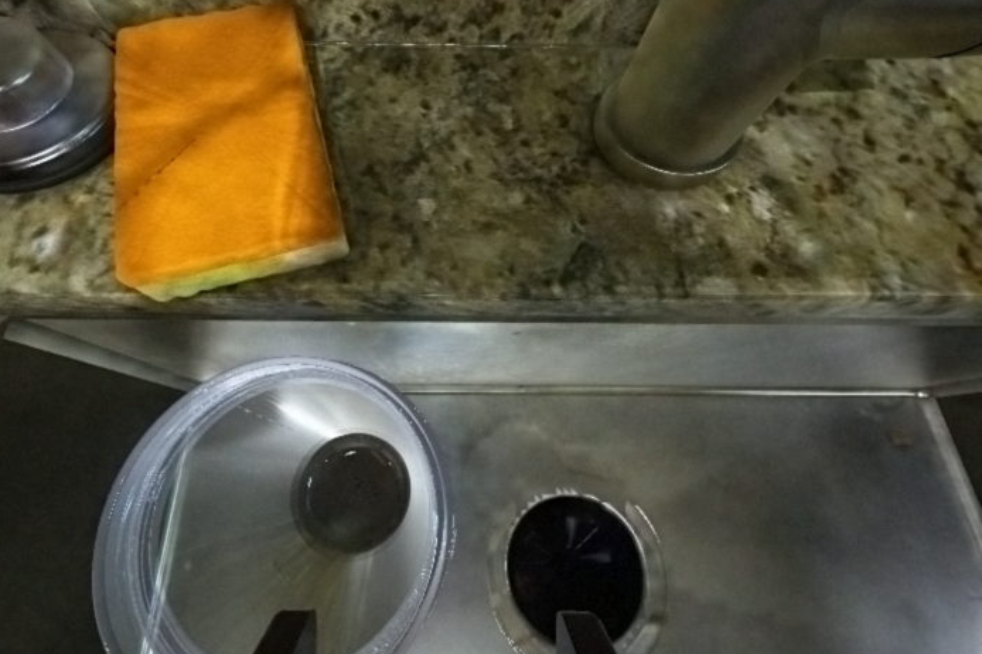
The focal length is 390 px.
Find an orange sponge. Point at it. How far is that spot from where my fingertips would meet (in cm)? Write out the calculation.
Where the fingertips would meet: pixel (437, 653), depth ≈ 7.2 cm
Orange sponge: pixel (217, 146), depth ≈ 13.6 cm
Ahead = object depth - fingertip depth = 13.6 - 7.2 = 6.4 cm
Right of the fingertips ≈ -7.6 cm
Down from the fingertips ≈ -12.2 cm
Straight-line distance = sqrt(ahead^2 + right^2 + down^2) = sqrt(6.4^2 + (-7.6)^2 + (-12.2)^2) = 15.7 cm
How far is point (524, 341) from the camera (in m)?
0.179
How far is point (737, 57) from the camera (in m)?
0.109
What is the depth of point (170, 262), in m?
0.120
